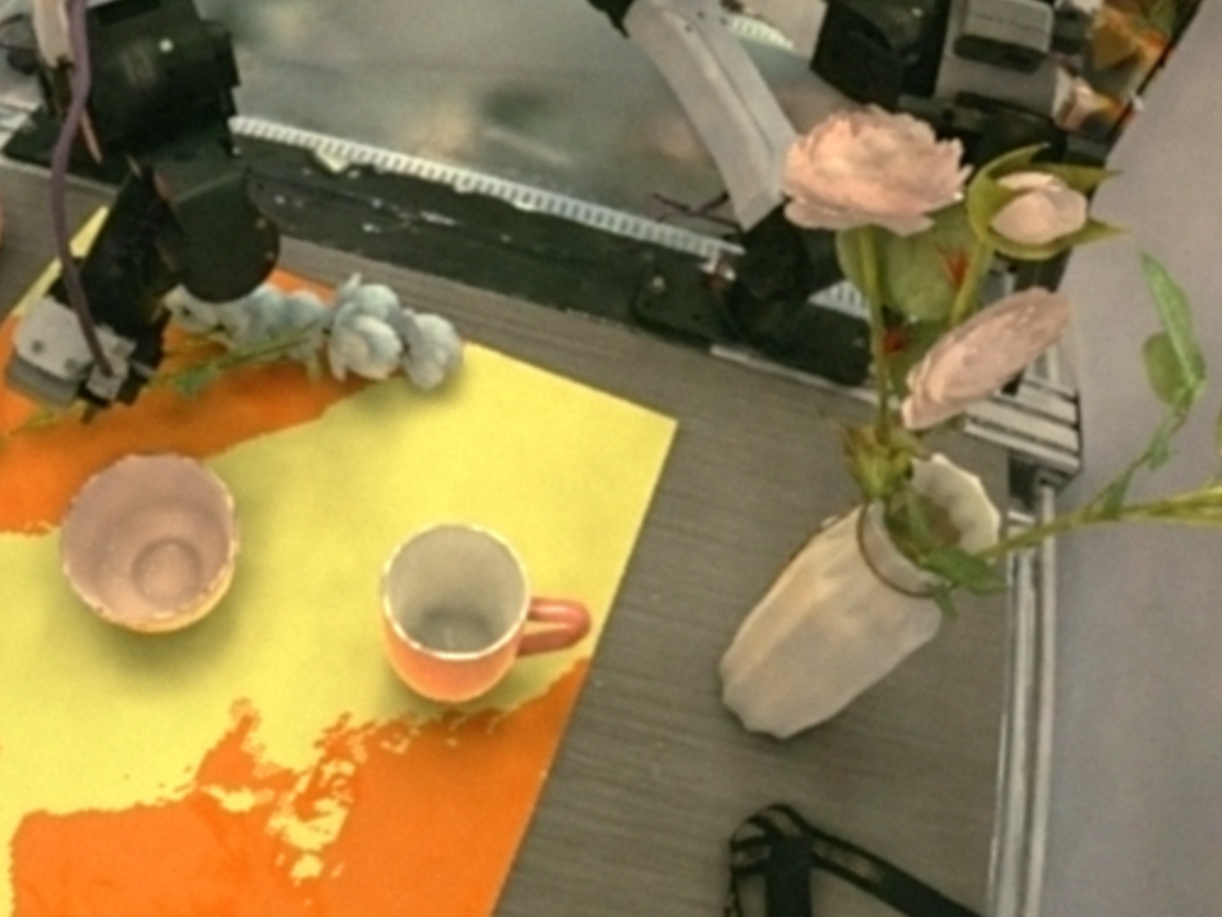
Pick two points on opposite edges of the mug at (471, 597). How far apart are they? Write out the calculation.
Real span ≈ 9.2 cm
Opposite edges: (435, 524), (507, 669)
Span in pixels = √((507 − 435)² + (669 − 524)²) = 162 px
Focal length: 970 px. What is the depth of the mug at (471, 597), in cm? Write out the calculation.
Distance from the camera = focal length × real span / span in pixels = 970 × 9.2 / 162 = 55.1 cm
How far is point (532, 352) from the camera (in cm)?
74.4
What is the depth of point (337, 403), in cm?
69.3
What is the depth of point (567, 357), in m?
0.746
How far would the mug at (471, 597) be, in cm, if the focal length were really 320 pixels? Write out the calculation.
Distance from the camera = focal length × real span / span in pixels = 320 × 9.2 / 162 = 18.2 cm
